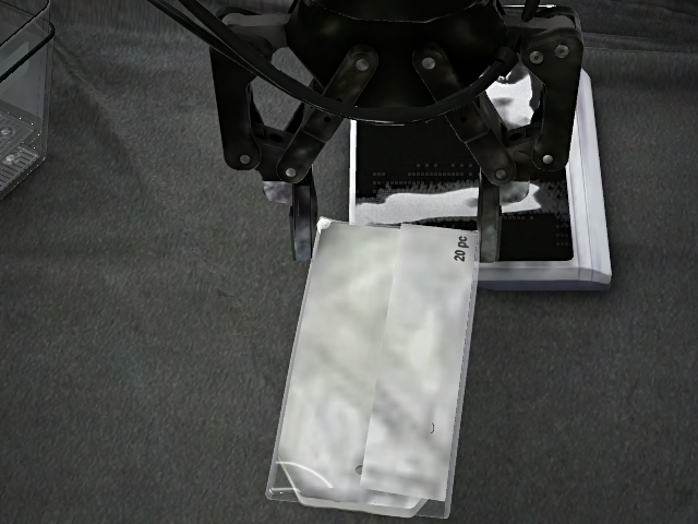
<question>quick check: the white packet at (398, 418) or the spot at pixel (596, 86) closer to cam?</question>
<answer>white packet at (398, 418)</answer>
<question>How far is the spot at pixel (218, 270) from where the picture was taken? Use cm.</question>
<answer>94.7</answer>
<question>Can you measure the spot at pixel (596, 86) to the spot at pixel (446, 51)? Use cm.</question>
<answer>26.9</answer>
